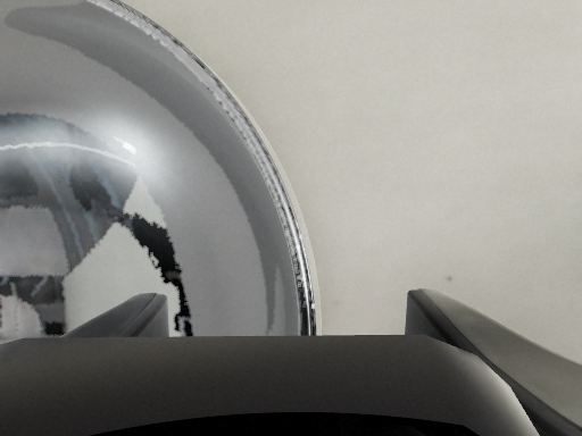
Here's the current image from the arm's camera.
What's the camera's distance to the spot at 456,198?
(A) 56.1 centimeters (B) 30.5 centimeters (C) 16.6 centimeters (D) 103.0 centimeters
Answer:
(C)
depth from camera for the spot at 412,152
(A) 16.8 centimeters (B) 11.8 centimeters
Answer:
(A)
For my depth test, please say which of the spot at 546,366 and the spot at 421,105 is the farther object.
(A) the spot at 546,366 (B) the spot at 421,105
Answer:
(B)
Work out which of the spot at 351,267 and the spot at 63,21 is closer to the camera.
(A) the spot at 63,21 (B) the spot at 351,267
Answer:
(A)
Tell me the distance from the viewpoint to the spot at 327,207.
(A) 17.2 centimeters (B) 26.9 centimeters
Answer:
(A)
